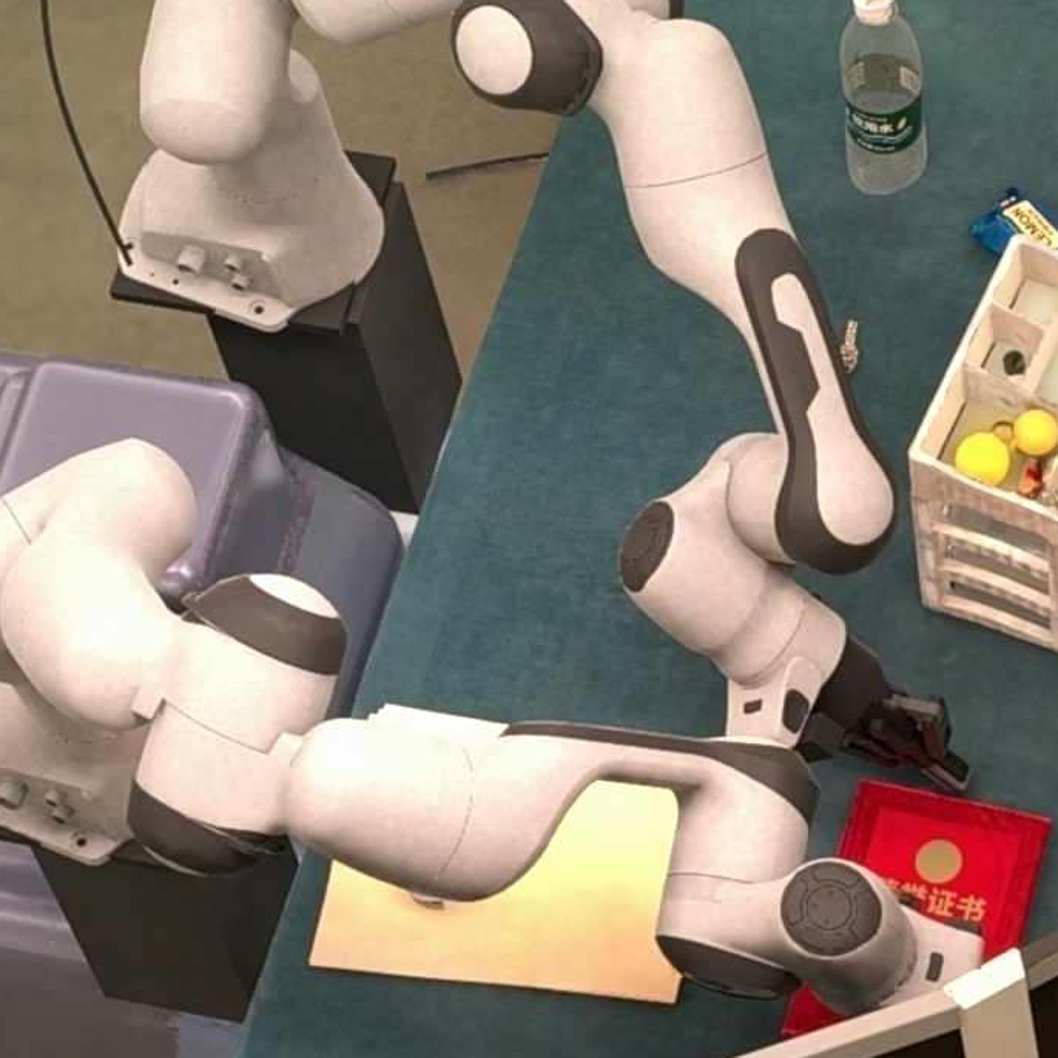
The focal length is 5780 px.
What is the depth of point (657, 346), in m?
4.74
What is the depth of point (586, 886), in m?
4.50
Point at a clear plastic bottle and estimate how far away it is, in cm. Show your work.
Pixel: (879, 110)
Edges: (843, 104), (922, 98)
Apparent span = √((922 − 843)² + (104 − 98)²) = 79 px
Real span ≈ 6.4 cm
Distance = focal length × real span / apparent span = 5780 × 6.4 / 79 = 468.3 cm
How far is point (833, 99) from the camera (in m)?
4.83
